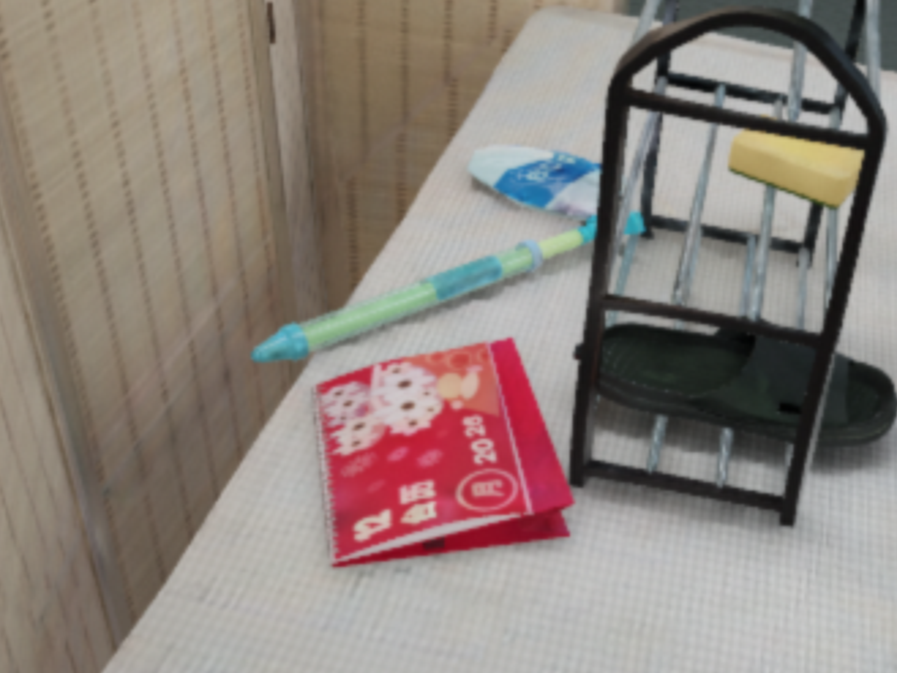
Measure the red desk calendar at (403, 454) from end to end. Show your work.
Actual size ≈ 18.1 cm
Edges: (319, 466), (550, 436)
Size in the image = √((550 − 319)² + (466 − 436)²) = 233 px
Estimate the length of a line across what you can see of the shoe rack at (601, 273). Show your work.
Actual size ≈ 18.3 cm
Edges: (602, 150), (872, 200)
Size in the image = √((872 − 602)² + (200 − 150)²) = 275 px
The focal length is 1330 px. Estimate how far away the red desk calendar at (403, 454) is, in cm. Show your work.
Distance from the camera = focal length × actual size / size in the image = 1330 × 18.1 / 233 = 103.3 cm
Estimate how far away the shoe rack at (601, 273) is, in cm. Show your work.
Distance from the camera = focal length × actual size / size in the image = 1330 × 18.3 / 275 = 88.5 cm
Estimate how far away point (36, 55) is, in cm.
103.5
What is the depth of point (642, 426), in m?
1.141
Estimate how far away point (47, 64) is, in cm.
105.0
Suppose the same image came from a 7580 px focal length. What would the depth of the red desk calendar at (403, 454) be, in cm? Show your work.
Distance from the camera = focal length × actual size / size in the image = 7580 × 18.1 / 233 = 588.8 cm
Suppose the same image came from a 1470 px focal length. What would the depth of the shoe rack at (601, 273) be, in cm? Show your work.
Distance from the camera = focal length × actual size / size in the image = 1470 × 18.3 / 275 = 97.8 cm
